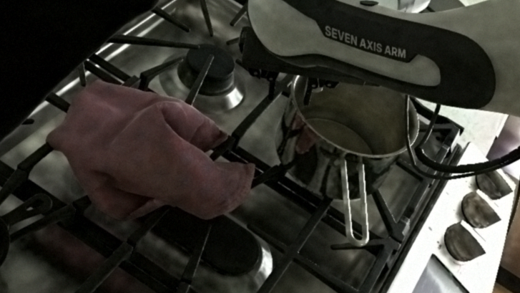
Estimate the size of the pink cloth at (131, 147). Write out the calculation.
Real size: about 22.7 cm
Edges: (70, 105), (224, 213)
Size in the image = sqrt((224 - 70)^2 + (213 - 105)^2) = 188 px
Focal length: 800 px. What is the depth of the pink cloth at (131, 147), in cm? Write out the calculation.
Distance from the camera = focal length * real size / size in the image = 800 * 22.7 / 188 = 96.6 cm
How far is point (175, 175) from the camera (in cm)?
89.2
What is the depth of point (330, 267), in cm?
103.5
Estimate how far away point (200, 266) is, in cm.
95.1
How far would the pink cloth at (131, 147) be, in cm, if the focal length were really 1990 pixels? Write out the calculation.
Distance from the camera = focal length * real size / size in the image = 1990 * 22.7 / 188 = 240.3 cm
